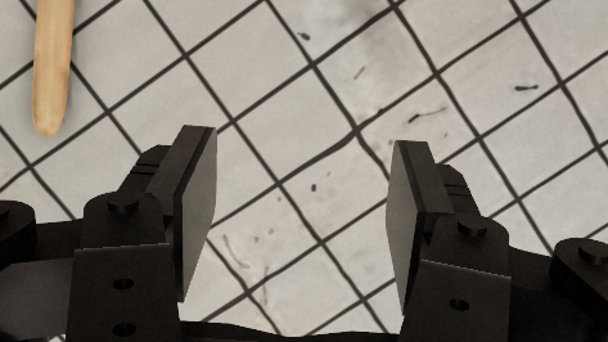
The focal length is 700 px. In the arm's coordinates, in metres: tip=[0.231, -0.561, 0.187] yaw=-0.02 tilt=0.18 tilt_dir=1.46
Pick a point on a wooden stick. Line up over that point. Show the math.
Wooden stick: at (50, 81)
Where the gripper would land: (304, 81)
Offset right in the picture: about -0.115 m
Offset up in the picture: about -0.007 m
Picture right, in the arm's axes = (cos(yaw), sin(yaw)) = (cos(-0.02), sin(-0.02)) = (1.000, -0.020)
Picture up, in the arm's axes = (-sin(yaw), cos(yaw)) = (0.020, 1.000)
Move = offset right * picture right + offset up * picture up = -0.115 * (1.000, -0.020) + (-0.007) * (0.020, 1.000) = (-0.115, -0.005) m
New position = tip + move = (0.231, -0.561) + (-0.115, -0.005) = (0.116, -0.566) m
Length of the move = sqrt((-0.115)^2 + (-0.005)^2) = 0.115 m
Already lined up (within 0.02 m)? 0.115 >= 0.02, so no
